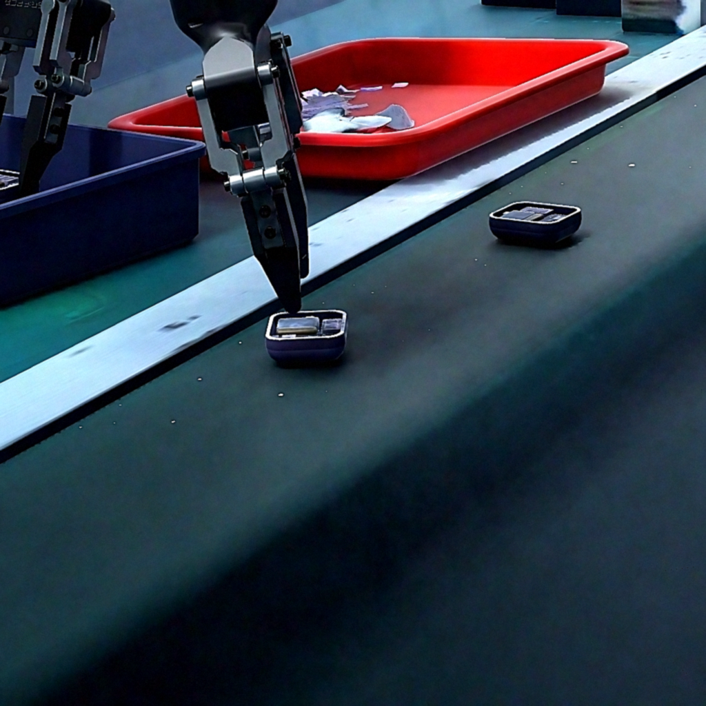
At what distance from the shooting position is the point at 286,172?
1079 mm

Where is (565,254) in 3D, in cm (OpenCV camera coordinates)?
(11.5, -5.3, 128.5)

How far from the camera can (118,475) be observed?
100.3 cm

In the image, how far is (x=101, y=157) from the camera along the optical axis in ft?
4.605

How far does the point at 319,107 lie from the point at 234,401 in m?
0.610

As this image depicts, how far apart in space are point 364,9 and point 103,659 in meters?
1.302

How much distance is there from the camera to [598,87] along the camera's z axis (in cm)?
162.2

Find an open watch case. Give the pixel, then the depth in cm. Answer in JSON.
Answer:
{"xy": [507, 218], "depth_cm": 130.3}

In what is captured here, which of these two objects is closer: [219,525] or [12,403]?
[219,525]

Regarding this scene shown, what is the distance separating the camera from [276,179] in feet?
3.492

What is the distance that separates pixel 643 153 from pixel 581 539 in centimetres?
62.6

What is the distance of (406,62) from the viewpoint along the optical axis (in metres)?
1.729

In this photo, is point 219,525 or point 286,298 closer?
point 219,525

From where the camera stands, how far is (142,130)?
4.914 ft

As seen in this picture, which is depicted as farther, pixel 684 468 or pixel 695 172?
pixel 695 172

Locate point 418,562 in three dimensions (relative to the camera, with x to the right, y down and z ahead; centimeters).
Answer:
(2.5, 7.9, 89.6)

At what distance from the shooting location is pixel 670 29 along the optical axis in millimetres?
1868

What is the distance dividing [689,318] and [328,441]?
230 millimetres
